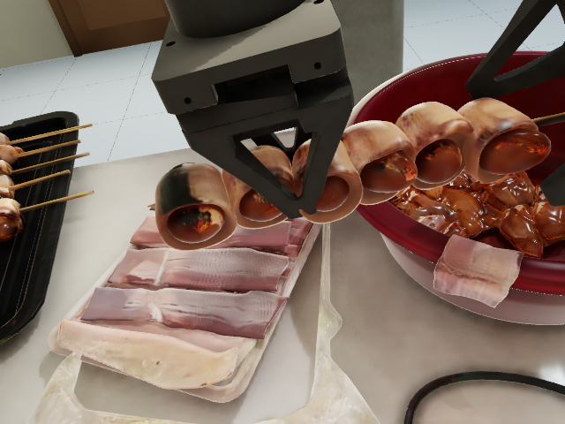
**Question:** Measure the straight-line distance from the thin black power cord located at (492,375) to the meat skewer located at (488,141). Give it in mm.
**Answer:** approximately 169 mm

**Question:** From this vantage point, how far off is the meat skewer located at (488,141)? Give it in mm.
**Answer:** approximately 232 mm

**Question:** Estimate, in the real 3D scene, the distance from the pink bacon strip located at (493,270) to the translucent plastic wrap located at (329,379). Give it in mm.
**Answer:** approximately 123 mm

